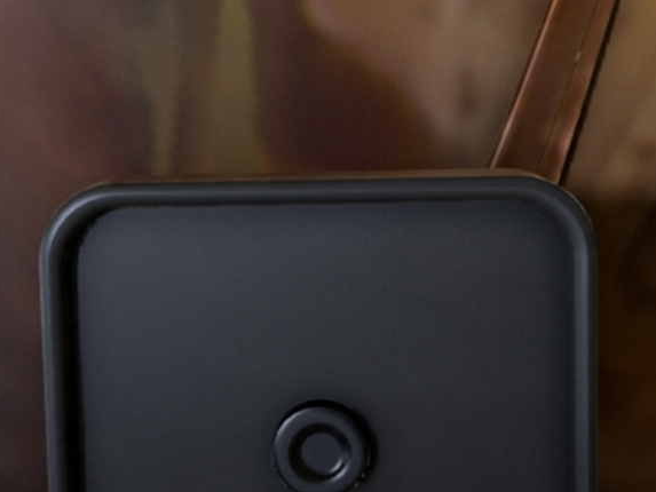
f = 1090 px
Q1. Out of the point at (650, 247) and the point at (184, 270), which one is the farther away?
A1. point at (650, 247)

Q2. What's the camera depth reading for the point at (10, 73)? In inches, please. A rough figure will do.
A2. 5

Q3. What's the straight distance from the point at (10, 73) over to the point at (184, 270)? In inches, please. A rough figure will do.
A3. 2

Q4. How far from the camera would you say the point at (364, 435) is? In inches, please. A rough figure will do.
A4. 4

